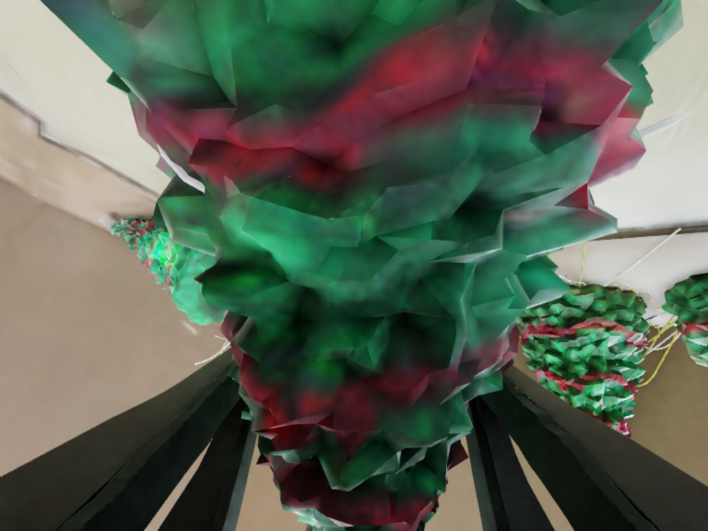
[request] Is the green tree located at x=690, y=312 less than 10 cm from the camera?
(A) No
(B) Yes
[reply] (A) No
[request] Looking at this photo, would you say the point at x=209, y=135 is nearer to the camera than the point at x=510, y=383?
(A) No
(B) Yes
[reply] (B) Yes
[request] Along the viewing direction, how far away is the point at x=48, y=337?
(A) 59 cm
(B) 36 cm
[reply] (B) 36 cm
